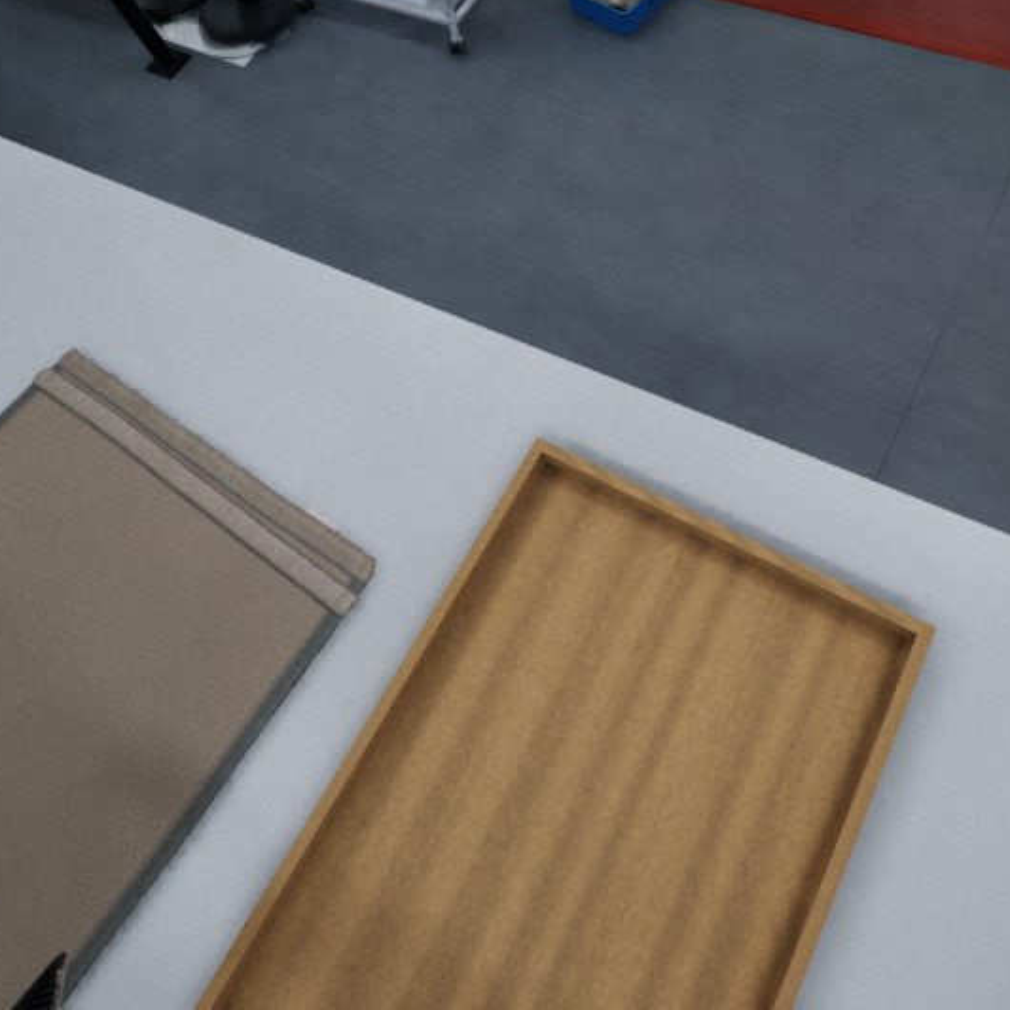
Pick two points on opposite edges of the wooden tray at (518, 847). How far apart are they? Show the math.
Physical span ≈ 24.5 cm
Edges: (384, 735), (791, 933)
Span in pixels = √((791 − 384)² + (933 − 735)²) = 453 px
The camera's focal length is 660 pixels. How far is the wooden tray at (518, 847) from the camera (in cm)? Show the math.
Depth = focal length × physical span / span in pixels = 660 × 24.5 / 453 = 35.7 cm
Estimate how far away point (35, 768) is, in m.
0.416
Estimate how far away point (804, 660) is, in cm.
38.6
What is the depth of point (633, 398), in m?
0.466
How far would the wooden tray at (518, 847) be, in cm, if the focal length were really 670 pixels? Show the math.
Depth = focal length × physical span / span in pixels = 670 × 24.5 / 453 = 36.2 cm
